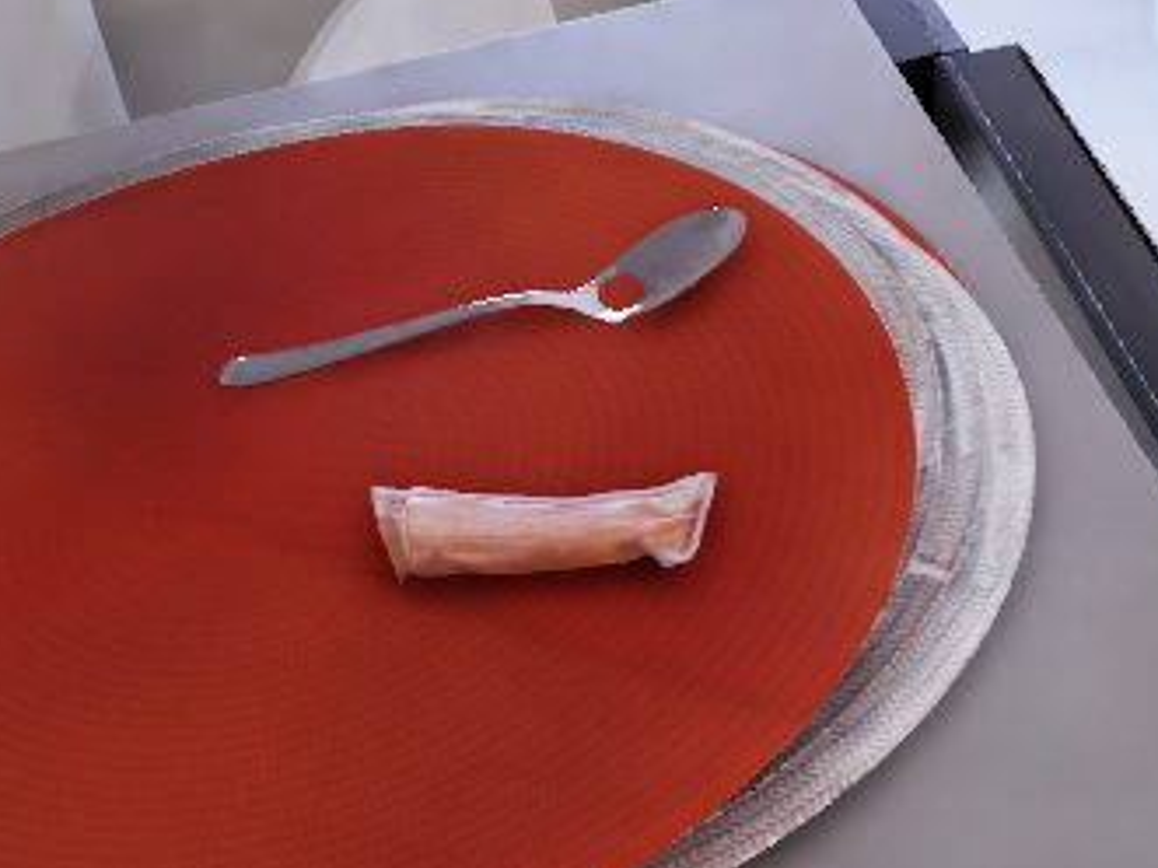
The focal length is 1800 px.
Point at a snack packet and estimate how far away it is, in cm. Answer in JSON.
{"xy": [547, 526], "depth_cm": 45.7}
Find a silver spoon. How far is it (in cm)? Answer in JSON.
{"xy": [701, 246], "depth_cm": 53.5}
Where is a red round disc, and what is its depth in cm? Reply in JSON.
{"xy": [78, 575], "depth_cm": 50.2}
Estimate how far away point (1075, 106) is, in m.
2.471
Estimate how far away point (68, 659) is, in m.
0.476
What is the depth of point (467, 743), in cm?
42.1
